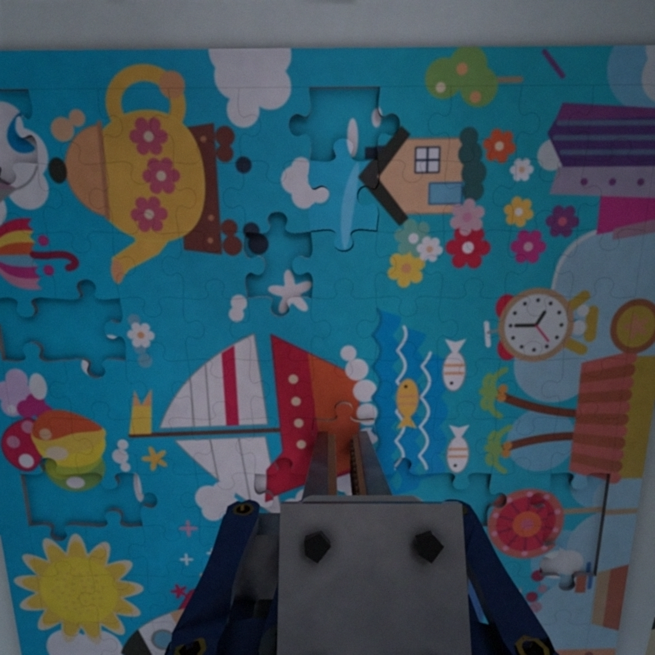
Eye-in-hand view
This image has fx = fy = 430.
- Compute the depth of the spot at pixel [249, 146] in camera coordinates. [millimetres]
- 170mm
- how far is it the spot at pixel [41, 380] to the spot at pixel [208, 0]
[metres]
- 0.172m
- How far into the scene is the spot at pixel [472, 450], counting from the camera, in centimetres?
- 19.5cm
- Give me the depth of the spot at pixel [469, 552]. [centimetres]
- 10.6cm
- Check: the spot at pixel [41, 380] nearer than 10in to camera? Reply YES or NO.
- YES
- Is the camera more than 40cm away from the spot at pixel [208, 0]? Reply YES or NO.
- NO
